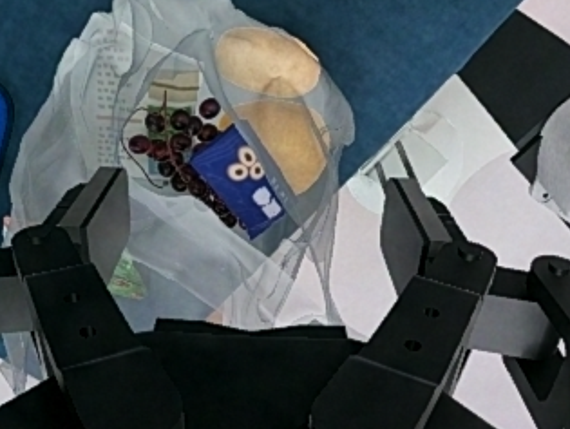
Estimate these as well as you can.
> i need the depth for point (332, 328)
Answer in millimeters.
About 91 mm from the camera.
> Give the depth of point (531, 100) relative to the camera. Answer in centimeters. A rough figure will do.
It's 63 cm away.
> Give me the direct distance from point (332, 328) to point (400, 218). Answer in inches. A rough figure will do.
About 2 in, straight-line.
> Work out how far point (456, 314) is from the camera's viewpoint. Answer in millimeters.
84 mm.
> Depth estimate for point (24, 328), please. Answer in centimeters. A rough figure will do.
11 cm.
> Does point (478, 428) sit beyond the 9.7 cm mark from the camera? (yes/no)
No.
